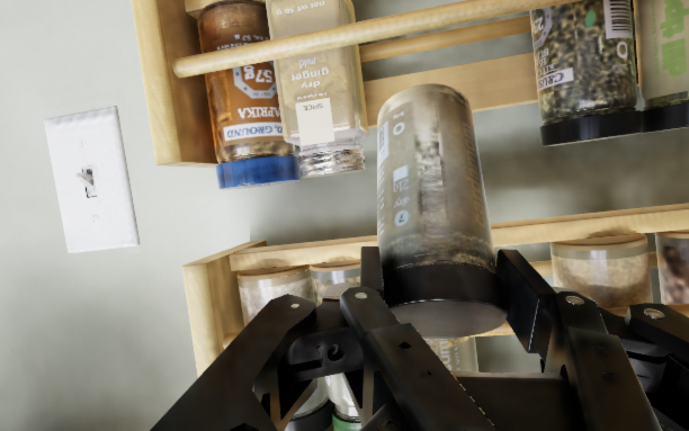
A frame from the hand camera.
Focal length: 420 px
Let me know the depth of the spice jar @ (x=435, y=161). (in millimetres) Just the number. 169
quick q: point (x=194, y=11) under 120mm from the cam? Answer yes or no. no
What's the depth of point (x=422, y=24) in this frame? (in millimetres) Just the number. 200
